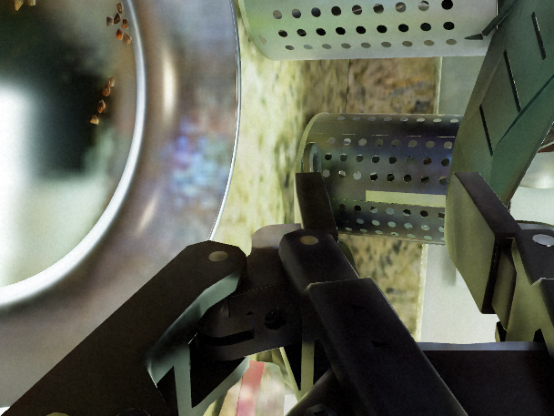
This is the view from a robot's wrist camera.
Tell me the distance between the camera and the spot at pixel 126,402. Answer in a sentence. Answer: It's 8 centimetres away.
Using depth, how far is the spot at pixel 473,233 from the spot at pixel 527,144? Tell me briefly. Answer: About 19 centimetres, straight-line.
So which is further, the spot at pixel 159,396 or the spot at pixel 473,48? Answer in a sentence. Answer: The spot at pixel 473,48 is deeper.
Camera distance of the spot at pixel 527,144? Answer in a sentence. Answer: Its depth is about 32 centimetres.
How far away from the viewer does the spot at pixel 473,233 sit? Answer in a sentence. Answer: It's 15 centimetres away.
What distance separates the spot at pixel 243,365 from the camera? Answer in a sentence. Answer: Its depth is about 13 centimetres.
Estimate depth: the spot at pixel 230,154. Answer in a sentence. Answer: I'd estimate 36 centimetres.
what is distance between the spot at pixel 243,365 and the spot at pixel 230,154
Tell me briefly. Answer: Roughly 25 centimetres in a straight line.
